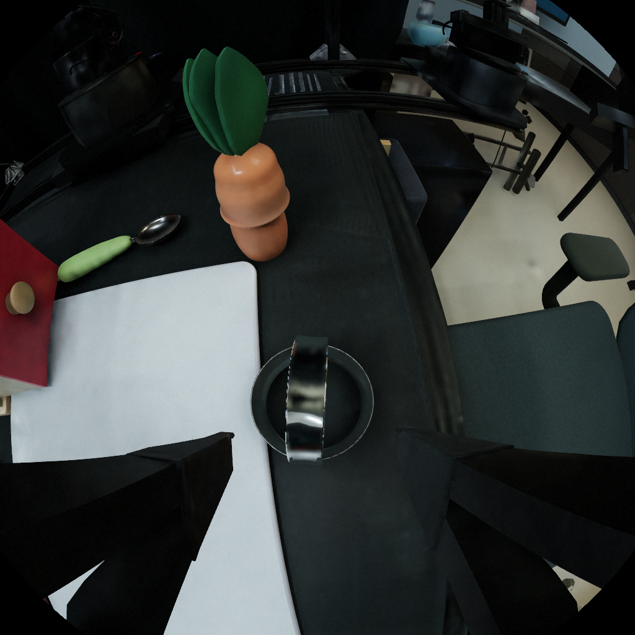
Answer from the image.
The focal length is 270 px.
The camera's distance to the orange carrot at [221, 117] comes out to 3.4 in.
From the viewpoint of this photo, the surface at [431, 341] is 6.3 in away.
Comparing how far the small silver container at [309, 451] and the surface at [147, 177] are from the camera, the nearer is the small silver container at [309, 451].
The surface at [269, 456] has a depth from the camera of 5.4 in.
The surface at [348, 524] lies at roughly 4.8 in from the camera.
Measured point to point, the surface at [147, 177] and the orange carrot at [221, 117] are 8.1 in apart.
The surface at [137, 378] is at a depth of 5.7 in.
